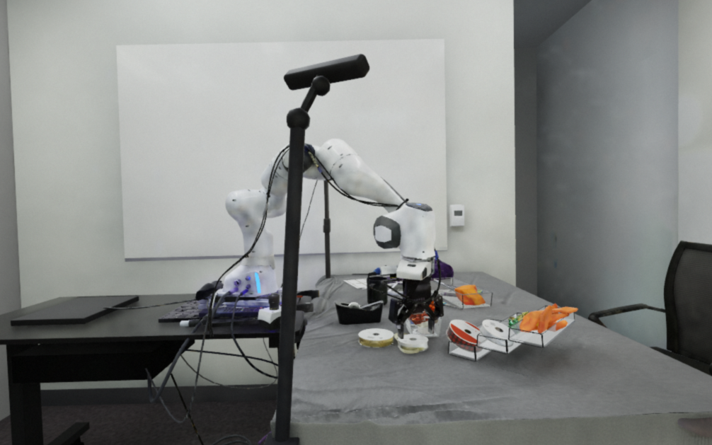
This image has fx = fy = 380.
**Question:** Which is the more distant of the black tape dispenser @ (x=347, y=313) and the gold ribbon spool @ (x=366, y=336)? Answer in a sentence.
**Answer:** The black tape dispenser sits farther back.

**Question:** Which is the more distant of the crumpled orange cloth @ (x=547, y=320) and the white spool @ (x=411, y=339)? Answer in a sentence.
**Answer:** The white spool sits farther back.

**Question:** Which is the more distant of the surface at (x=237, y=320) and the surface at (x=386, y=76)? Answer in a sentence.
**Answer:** The surface at (x=386, y=76) sits farther back.

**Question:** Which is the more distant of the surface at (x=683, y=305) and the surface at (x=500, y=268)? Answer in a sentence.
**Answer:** The surface at (x=500, y=268) sits farther back.

